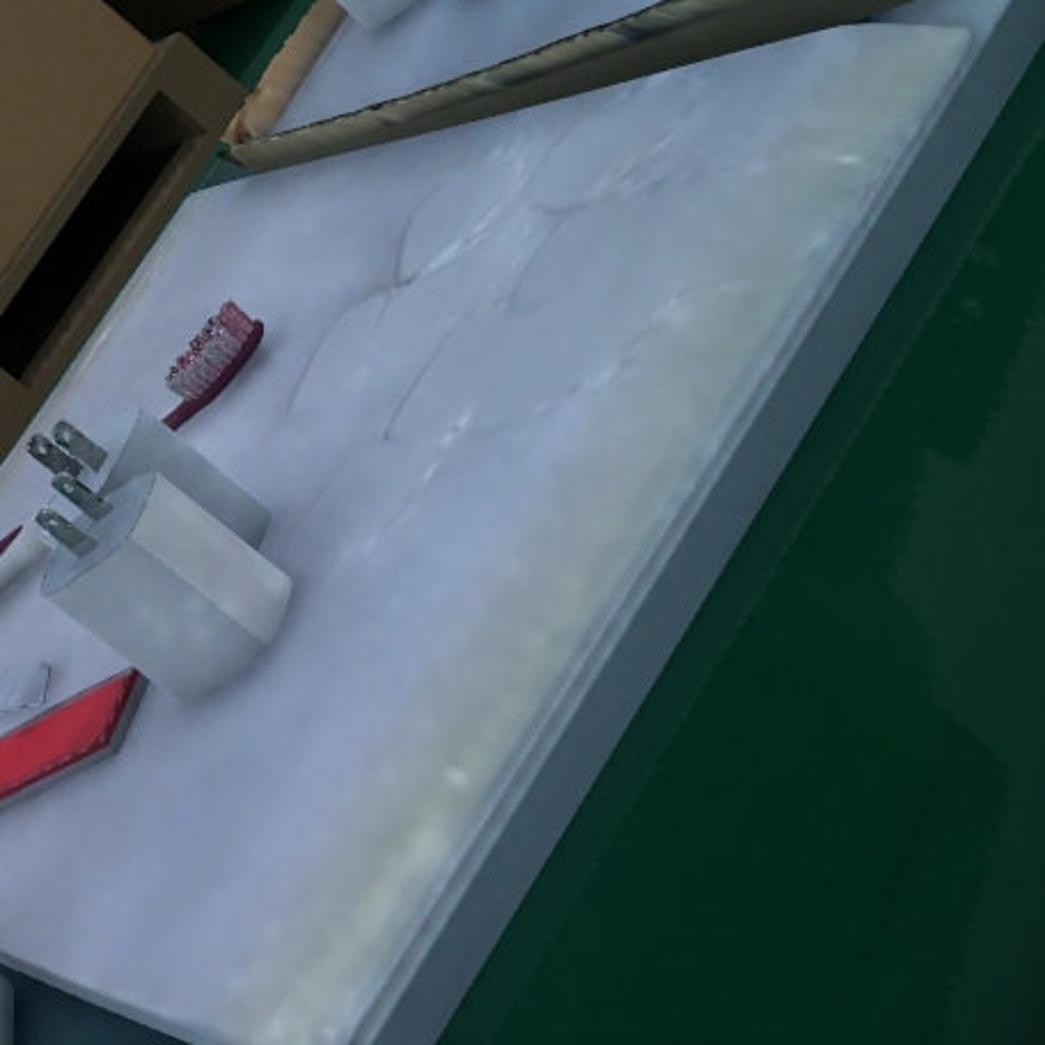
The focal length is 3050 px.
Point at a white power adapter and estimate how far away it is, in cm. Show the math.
Location: (211, 592)
Edge pixels: (79, 518), (258, 657)
Span in the image = sqrt((258 - 79)^2 + (657 - 518)^2) = 227 px
Real span: about 5.9 cm
Depth = focal length * real span / span in the image = 3050 * 5.9 / 227 = 79.3 cm
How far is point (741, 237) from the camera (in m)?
0.681
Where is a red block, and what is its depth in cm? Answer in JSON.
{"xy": [30, 766], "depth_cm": 80.0}
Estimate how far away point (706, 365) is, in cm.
66.3
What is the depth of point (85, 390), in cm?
100.5
